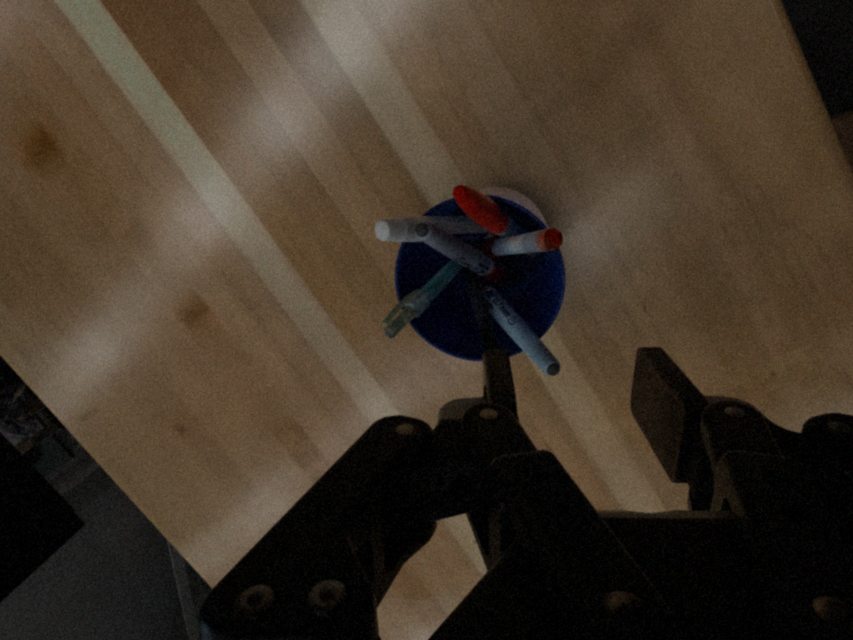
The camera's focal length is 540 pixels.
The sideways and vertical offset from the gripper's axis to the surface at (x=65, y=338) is 34.8 cm to the left and 8.8 cm down.
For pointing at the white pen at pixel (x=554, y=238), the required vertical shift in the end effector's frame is up.
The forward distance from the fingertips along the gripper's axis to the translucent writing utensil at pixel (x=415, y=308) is 9.7 cm.
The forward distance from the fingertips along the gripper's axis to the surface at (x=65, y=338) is 24.5 cm.
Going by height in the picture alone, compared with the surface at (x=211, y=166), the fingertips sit lower.
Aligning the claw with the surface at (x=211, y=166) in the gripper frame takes 19.7 cm to the left and 4.5 cm up.
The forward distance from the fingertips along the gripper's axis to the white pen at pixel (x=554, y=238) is 4.7 cm.
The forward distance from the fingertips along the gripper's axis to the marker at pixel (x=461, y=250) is 9.8 cm.
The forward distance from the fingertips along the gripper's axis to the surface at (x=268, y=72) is 21.1 cm.
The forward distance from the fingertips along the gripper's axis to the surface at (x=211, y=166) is 21.9 cm.
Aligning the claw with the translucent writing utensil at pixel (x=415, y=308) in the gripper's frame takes 5.4 cm to the left and 1.1 cm down.
